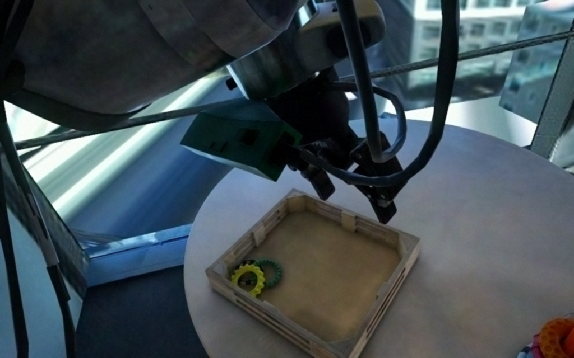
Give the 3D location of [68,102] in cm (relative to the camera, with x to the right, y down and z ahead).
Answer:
(-12.2, -4.3, 20.5)

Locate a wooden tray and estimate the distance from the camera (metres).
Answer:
[326,263], 0.736 metres

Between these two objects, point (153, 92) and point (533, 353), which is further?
point (533, 353)

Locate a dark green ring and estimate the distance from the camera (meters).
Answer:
[277, 267], 0.729 meters

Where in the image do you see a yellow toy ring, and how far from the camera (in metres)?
(255,291), 0.681 metres

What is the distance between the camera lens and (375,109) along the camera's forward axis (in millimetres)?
113

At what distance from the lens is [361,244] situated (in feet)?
2.51

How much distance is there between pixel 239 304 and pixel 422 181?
1.740 ft

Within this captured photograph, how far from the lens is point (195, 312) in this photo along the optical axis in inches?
26.93

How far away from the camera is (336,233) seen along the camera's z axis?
79.6cm

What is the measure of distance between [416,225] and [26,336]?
73.6 cm

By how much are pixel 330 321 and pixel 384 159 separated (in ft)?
1.78

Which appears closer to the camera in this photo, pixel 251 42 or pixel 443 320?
pixel 251 42

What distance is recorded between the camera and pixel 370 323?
0.59 meters

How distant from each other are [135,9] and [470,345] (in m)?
0.65

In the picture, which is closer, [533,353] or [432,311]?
[533,353]

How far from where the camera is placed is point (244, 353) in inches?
24.17

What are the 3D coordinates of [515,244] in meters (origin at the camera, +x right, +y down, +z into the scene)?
(0.453, 0.131, 0.729)

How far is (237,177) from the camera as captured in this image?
1.00 metres

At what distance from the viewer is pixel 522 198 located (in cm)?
82.7
